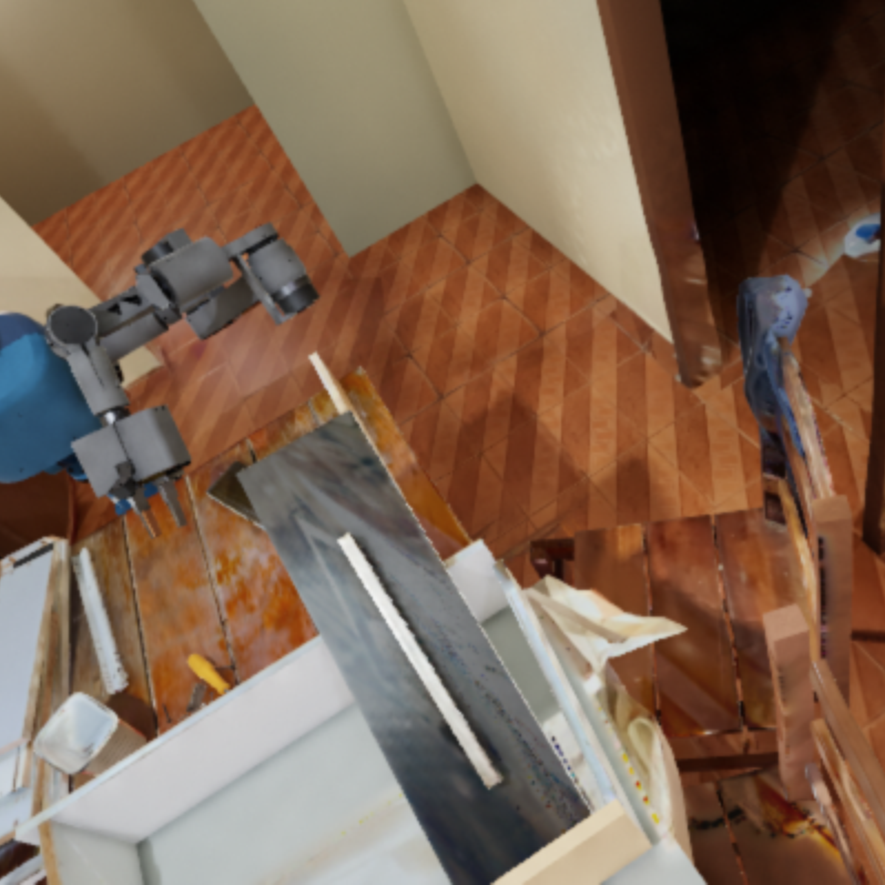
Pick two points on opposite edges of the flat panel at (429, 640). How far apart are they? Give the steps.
Actual size ~ 16.5 cm
Endpoints: (348, 687), (474, 615)
Size in the image = sqrt((474 - 348)**2 + (687 - 615)**2) = 145 px
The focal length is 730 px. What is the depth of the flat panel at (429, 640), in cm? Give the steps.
Depth = focal length * actual size / size in the image = 730 * 16.5 / 145 = 83.1 cm
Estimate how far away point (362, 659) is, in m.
0.85
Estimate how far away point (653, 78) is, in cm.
155.2
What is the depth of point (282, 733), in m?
0.96
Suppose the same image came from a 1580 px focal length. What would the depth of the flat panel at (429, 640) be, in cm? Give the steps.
Depth = focal length * actual size / size in the image = 1580 * 16.5 / 145 = 179.8 cm
